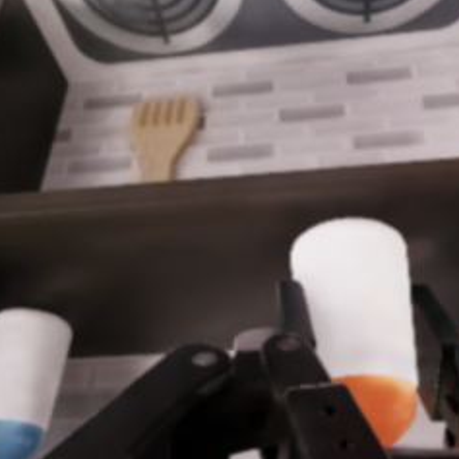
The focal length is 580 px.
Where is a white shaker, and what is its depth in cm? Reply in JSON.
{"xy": [12, 363], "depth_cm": 22.8}
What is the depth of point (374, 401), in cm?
13.8
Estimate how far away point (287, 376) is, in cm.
11.1
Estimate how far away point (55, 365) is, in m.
0.24
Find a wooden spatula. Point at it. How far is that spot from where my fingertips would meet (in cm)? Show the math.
Where the fingertips would meet: at (349, 312), depth ≈ 17.2 cm
Wooden spatula: at (171, 132), depth ≈ 36.2 cm
Forward = object depth − fingertip depth = 36.2 − 17.2 = 19.0 cm
Right of the fingertips ≈ -8.5 cm
Down from the fingertips ≈ -8.5 cm
Total distance = √(forward² + right² + down²) = √(19.0² + (-8.5)² + (-8.5)²) = 22.5 cm
